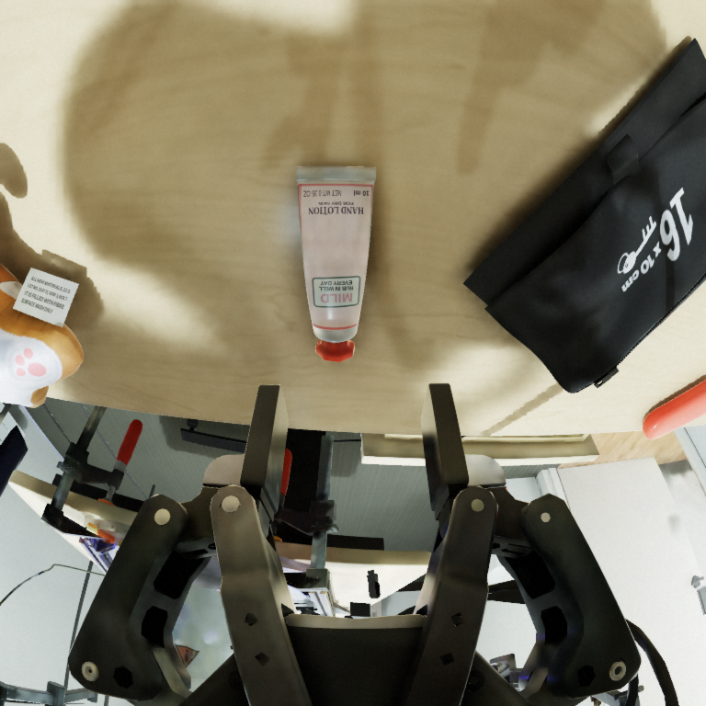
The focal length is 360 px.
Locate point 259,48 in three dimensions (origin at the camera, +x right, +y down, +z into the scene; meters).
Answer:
(-0.032, -0.104, 0.091)

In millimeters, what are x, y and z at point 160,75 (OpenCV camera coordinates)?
(-71, -102, 93)

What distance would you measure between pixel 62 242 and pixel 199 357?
0.322 feet

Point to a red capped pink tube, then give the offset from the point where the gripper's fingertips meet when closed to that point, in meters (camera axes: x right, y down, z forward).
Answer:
(348, 210), offset (-0.002, -0.069, 0.004)

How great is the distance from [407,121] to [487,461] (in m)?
0.116

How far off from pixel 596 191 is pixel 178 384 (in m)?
0.236

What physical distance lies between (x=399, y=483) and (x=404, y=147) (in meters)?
1.891

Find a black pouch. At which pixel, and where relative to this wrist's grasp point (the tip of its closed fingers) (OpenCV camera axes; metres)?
(586, 232), offset (0.094, -0.064, -0.004)

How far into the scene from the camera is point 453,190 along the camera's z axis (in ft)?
0.422

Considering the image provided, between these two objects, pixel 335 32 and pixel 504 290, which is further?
pixel 504 290

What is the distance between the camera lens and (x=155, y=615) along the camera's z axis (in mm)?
73

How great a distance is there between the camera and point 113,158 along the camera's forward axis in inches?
4.42

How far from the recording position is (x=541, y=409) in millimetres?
220

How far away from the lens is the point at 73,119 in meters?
0.097

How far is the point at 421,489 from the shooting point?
74.25 inches

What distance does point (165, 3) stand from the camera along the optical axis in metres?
0.073

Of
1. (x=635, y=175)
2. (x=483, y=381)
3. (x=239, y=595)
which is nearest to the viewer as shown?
(x=239, y=595)

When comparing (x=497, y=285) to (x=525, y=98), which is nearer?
(x=525, y=98)

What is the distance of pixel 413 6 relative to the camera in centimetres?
8.2
